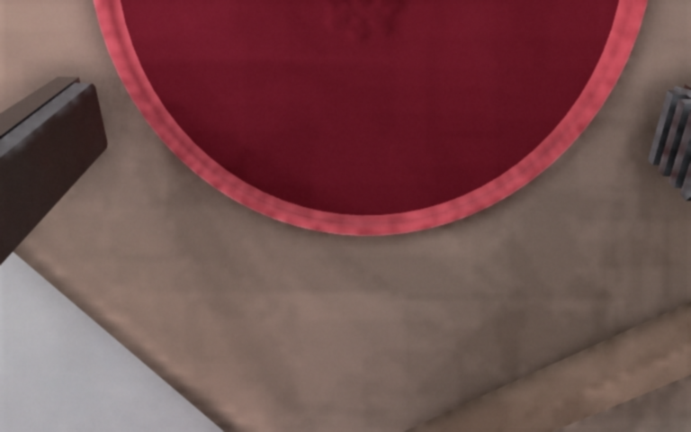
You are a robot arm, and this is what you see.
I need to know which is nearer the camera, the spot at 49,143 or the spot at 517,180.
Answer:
the spot at 49,143
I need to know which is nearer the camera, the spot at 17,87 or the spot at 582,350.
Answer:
the spot at 17,87
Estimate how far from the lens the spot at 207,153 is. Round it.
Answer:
12 cm
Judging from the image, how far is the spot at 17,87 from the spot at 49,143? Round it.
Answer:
4 cm
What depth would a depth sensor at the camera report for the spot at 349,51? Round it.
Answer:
10 cm
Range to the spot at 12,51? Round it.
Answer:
11 cm
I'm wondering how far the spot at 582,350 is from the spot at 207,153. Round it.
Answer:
10 cm
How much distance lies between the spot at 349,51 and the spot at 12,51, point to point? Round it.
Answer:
6 cm
